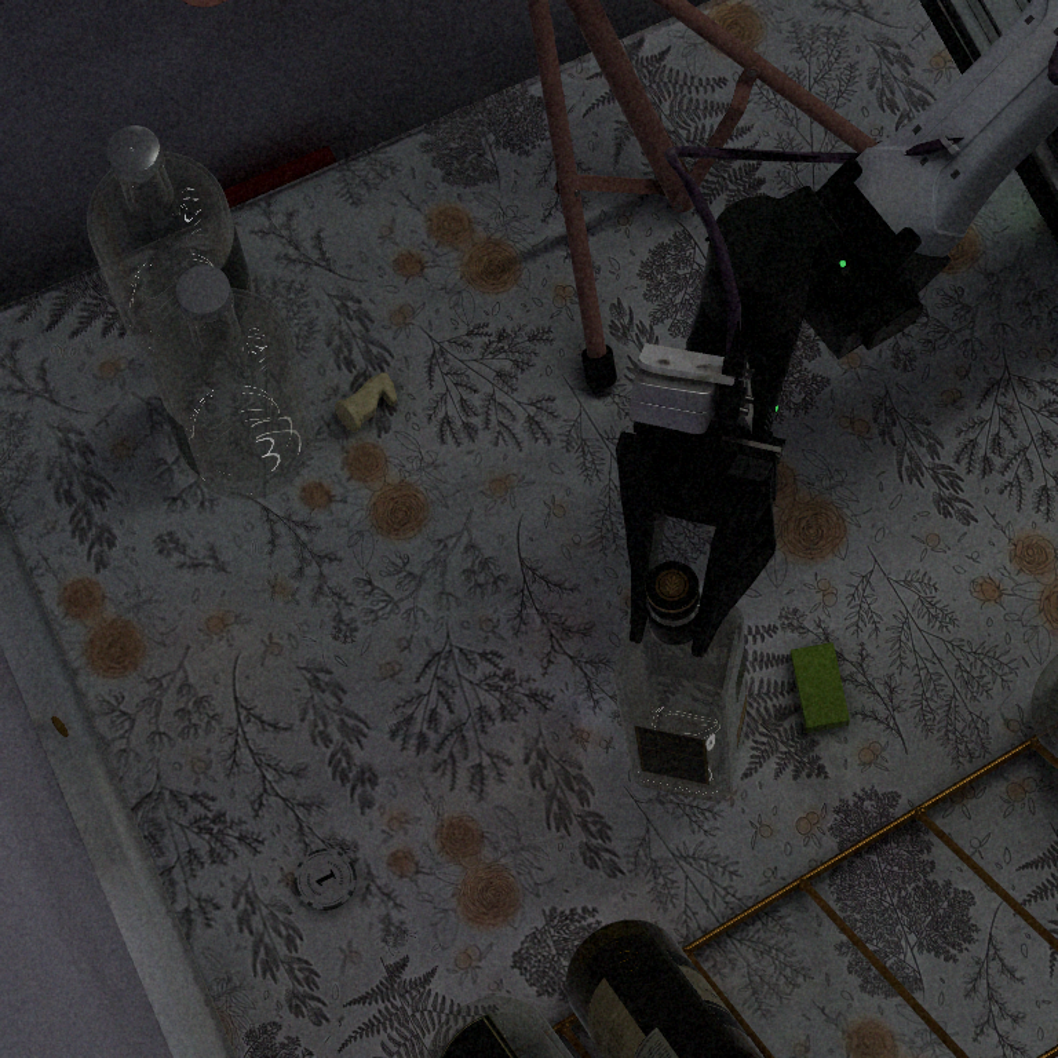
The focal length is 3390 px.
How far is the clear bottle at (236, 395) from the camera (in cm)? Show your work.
Actual span ≈ 8.8 cm
Edges: (166, 416), (302, 376)
Apparent span = √((302 − 166)² + (416 − 376)²) = 142 px
Distance from the camera = focal length × actual span / apparent span = 3390 × 8.8 / 142 = 210.1 cm
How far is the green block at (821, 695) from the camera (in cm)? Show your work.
Actual span ≈ 5.4 cm
Edges: (811, 646), (828, 728)
Apparent span = √((828 − 811)² + (728 − 646)²) = 84 px
Distance from the camera = focal length × actual span / apparent span = 3390 × 5.4 / 84 = 217.9 cm
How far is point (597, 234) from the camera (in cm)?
225.7
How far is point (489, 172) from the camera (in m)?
2.28
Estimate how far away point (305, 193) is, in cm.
227.9
